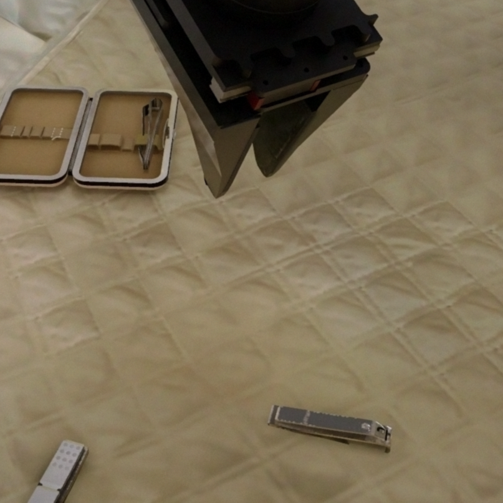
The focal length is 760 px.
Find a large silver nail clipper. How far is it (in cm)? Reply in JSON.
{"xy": [50, 492], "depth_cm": 31.8}
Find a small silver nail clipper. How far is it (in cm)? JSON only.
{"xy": [278, 416], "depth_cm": 35.2}
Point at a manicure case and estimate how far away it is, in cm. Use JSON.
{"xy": [101, 128], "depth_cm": 52.1}
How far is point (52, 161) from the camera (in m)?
0.492
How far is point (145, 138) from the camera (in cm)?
50.1
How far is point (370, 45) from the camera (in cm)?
32.5
